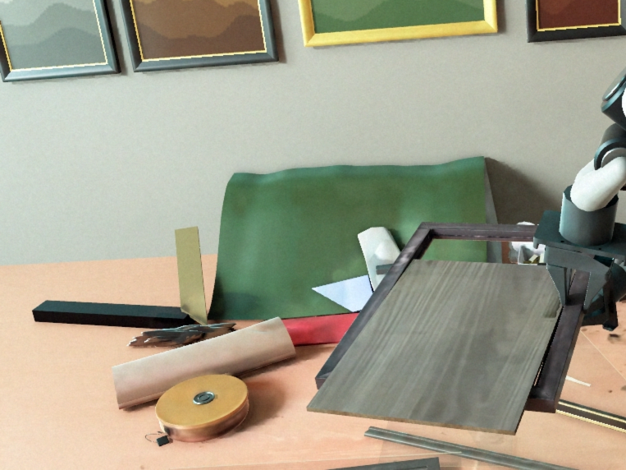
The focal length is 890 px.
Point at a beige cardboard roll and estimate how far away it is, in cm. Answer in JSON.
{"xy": [273, 348], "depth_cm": 177.1}
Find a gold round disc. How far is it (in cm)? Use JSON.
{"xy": [194, 407], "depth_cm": 158.9}
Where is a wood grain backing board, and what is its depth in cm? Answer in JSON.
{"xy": [490, 327], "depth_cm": 97.1}
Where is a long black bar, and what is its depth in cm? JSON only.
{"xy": [91, 315], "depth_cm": 201.2}
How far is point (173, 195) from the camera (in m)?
2.30
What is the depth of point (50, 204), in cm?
233.4
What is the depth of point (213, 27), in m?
2.13
